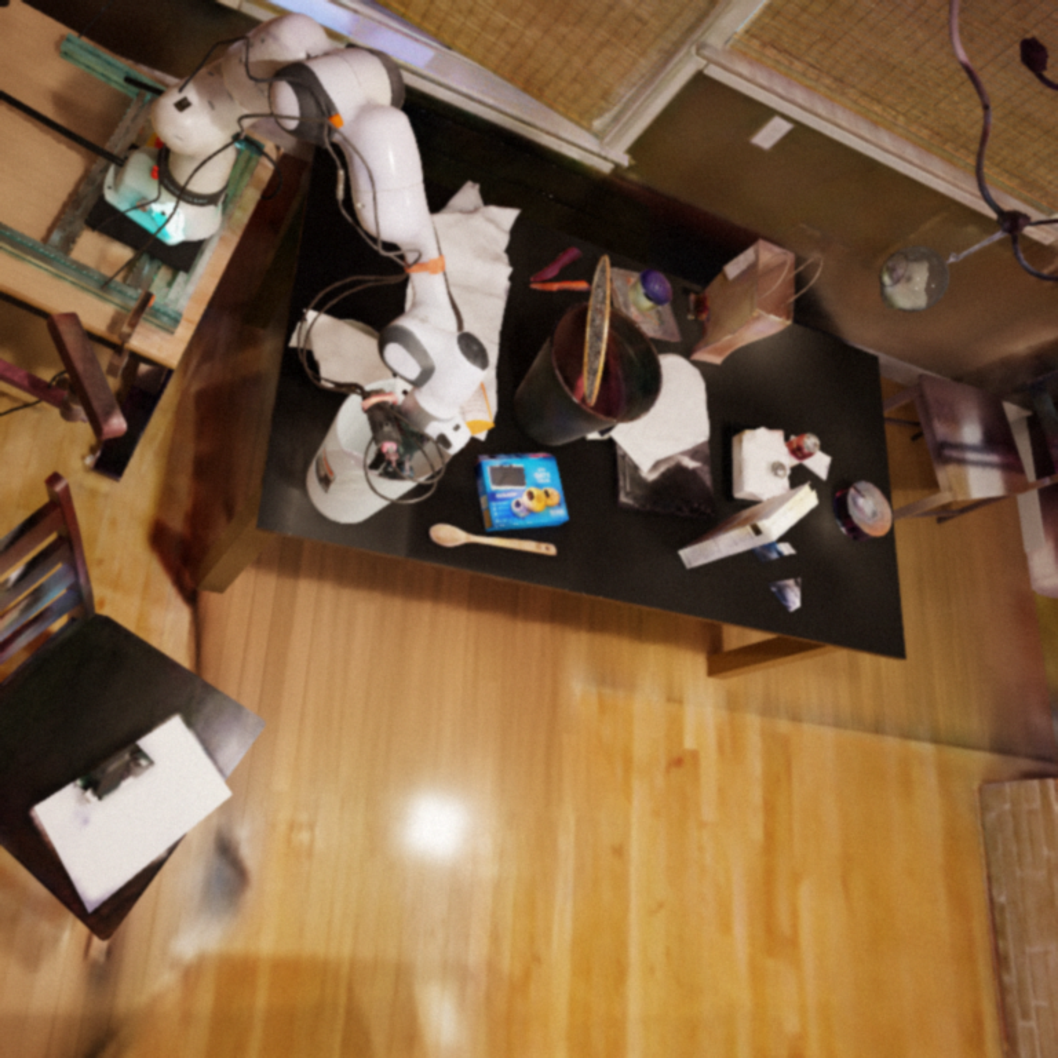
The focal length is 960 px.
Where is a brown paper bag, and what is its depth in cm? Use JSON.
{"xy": [768, 277], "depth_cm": 251.3}
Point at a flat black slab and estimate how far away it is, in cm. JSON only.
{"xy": [700, 452], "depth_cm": 243.1}
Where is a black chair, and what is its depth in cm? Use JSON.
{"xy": [46, 743], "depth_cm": 184.8}
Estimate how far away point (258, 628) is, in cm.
255.7
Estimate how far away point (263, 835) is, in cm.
241.4
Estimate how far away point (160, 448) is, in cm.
257.2
